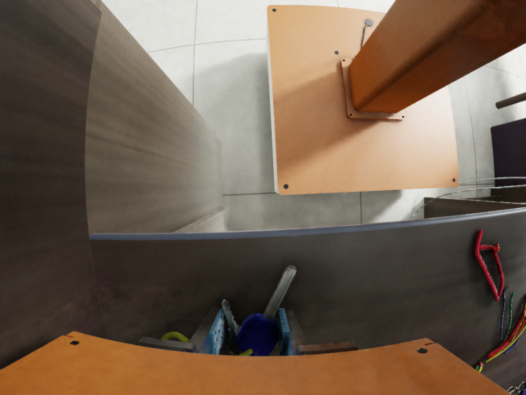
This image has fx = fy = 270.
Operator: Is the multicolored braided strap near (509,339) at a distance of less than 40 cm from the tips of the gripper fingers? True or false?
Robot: True
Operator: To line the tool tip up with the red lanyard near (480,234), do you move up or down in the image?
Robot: Camera frame says up.
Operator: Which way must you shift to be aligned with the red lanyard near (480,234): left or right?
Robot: I'd say right.
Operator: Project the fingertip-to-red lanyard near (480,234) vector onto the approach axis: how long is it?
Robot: Roughly 0.6 cm ahead of the tips.
